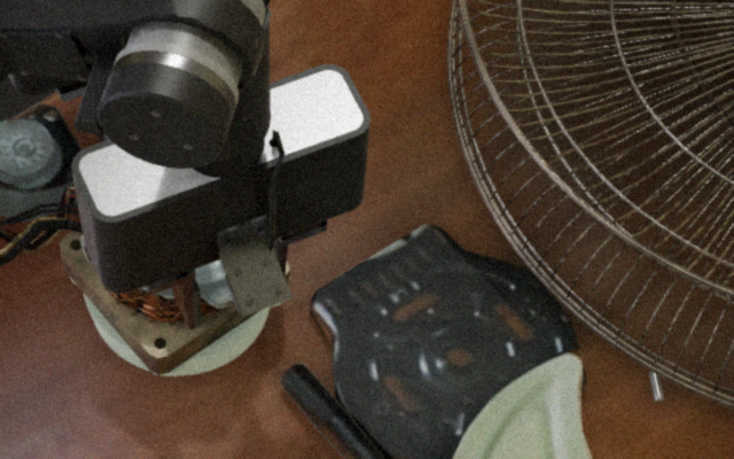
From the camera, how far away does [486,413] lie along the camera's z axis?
1.50 meters

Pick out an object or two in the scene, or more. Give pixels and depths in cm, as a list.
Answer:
- black screwdriver (293, 383): 152.3 cm
- metal fan guard (466, 26): 152.4 cm

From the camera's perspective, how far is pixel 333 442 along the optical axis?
4.956ft

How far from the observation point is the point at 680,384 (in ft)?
5.04

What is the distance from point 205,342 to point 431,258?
15.0 cm

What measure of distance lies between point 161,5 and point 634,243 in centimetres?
37.9

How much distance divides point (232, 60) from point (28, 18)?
9.7 cm

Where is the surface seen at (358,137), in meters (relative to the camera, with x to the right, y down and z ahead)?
(-0.004, -0.046, 1.343)

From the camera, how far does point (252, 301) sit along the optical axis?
4.500ft

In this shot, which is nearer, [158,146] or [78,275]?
[158,146]

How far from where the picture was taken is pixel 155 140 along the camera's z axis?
1176 mm

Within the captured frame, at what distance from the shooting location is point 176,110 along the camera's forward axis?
3.778 ft

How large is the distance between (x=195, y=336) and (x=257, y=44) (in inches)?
13.30

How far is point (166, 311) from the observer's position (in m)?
1.49

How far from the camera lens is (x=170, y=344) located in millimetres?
1487

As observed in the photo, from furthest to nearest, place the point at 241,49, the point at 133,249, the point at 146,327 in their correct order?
the point at 146,327 → the point at 133,249 → the point at 241,49

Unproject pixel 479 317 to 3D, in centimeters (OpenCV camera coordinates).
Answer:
(6.4, 5.0, 155.4)
